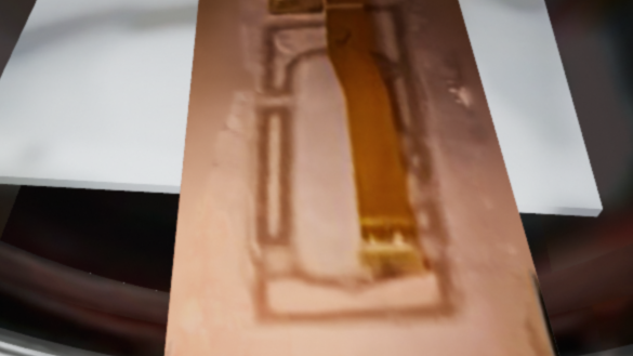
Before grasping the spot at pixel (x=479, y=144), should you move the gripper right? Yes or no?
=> Yes.
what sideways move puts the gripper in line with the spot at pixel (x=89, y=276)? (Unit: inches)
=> 2.3 inches left.
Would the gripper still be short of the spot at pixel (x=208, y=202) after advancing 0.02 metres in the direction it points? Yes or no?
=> Yes.
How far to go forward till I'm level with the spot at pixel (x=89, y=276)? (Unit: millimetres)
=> ~60 millimetres.
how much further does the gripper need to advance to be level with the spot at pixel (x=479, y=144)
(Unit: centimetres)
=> ~6.5 centimetres.
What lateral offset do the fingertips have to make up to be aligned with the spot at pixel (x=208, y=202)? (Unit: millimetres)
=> 25 millimetres left.
